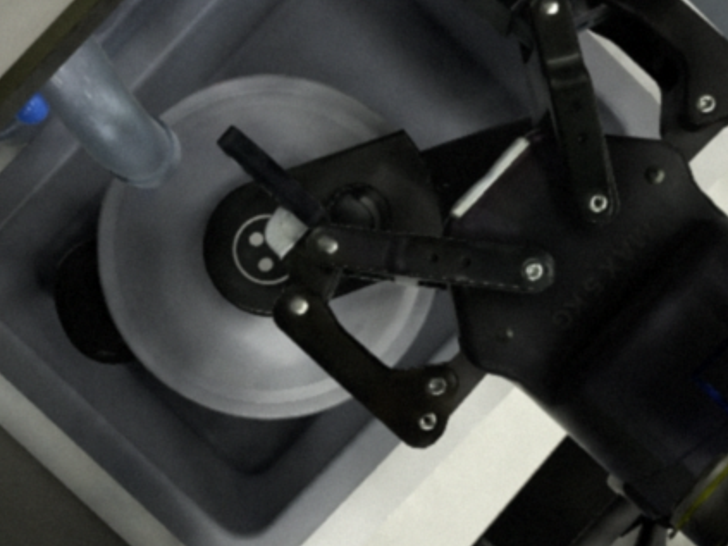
Question: i need the depth for pixel (62, 114)
(Unit: inches) Tell me briefly.
Answer: Seen from the camera, pixel (62, 114) lies at a depth of 8.5 inches.

Question: i need the depth for pixel (351, 367)
(Unit: inches) Tell me briefly.
Answer: Seen from the camera, pixel (351, 367) lies at a depth of 10.5 inches.

Question: i need the depth for pixel (98, 116)
(Unit: inches) Tell me briefly.
Answer: Seen from the camera, pixel (98, 116) lies at a depth of 8.5 inches.

Question: i need the depth for pixel (259, 219)
(Unit: inches) Tell me briefly.
Answer: Seen from the camera, pixel (259, 219) lies at a depth of 13.5 inches.

